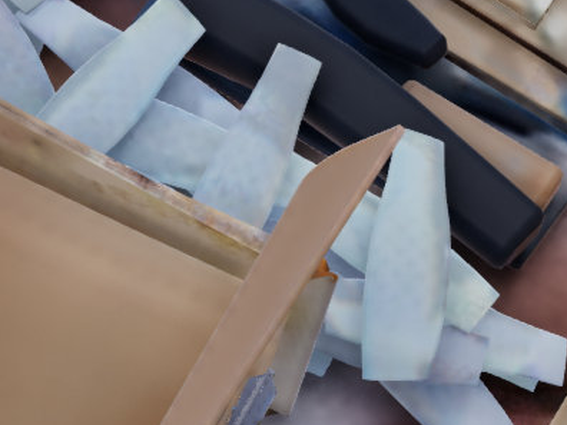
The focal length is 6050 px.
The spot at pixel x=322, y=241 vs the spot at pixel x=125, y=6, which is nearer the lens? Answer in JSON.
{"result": "spot at pixel x=322, y=241"}

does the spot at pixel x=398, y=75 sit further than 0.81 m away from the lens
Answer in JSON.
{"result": true}

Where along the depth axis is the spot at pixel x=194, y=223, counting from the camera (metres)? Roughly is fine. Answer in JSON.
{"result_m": 1.8}

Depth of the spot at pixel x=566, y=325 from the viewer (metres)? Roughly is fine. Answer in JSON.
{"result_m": 1.9}

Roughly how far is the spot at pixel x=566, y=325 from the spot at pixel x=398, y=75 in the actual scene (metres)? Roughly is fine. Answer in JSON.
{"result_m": 0.1}

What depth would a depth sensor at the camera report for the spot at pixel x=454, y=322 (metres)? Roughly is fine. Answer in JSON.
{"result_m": 1.9}

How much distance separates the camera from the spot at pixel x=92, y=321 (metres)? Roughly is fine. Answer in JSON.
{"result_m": 1.8}

